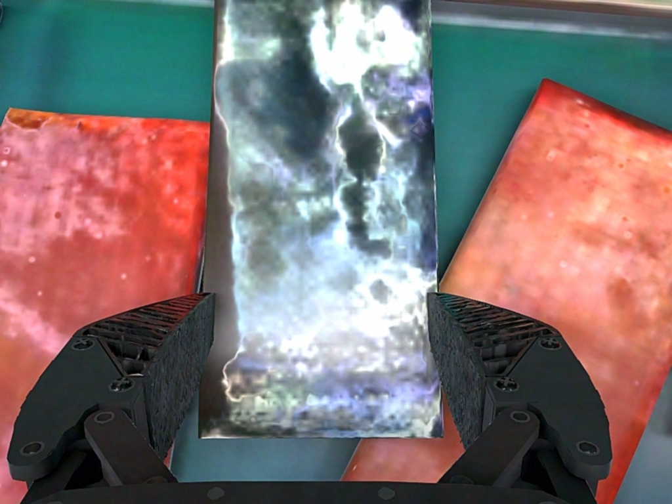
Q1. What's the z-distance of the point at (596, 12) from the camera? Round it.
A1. 27 cm.

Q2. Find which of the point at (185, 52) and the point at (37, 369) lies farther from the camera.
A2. The point at (185, 52).

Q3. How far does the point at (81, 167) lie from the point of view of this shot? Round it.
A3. 24 cm.

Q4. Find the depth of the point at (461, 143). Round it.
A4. 26 cm.

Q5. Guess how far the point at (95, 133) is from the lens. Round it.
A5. 24 cm.

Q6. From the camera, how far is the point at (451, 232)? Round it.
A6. 25 cm.

